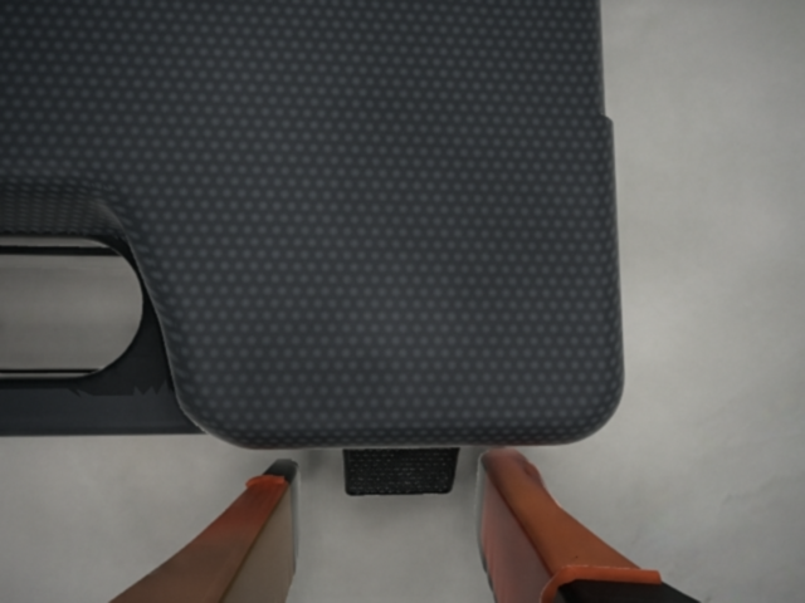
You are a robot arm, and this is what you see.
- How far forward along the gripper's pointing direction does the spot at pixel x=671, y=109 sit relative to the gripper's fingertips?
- 5.1 cm.
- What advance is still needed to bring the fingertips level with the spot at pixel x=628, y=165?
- 4.5 cm.
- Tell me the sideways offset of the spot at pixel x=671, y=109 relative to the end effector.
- 9.0 cm right.
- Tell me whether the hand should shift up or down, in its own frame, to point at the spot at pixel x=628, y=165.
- Up.
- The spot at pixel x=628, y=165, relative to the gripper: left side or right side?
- Right.
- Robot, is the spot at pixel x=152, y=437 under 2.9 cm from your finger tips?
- No.
